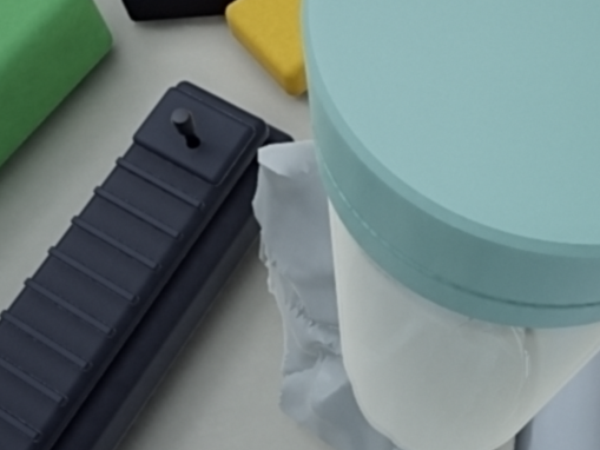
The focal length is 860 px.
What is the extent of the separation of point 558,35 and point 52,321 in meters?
0.232

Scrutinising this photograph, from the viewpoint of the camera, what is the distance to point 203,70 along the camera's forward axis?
38.9 cm

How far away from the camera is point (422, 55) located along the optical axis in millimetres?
120

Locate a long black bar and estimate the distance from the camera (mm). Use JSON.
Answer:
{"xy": [96, 342], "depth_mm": 302}

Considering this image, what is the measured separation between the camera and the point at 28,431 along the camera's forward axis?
28.9cm

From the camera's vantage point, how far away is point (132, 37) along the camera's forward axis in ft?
1.312

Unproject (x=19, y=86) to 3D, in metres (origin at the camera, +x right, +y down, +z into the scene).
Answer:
(-0.114, -0.056, 0.358)

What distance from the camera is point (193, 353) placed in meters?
0.338

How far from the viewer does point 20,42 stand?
349 millimetres

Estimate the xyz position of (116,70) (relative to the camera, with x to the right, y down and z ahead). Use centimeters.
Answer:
(-8.3, -7.0, 39.4)

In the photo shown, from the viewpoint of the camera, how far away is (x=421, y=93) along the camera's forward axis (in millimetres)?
118

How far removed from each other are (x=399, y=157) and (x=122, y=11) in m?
0.320

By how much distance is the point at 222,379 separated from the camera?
33.3 cm
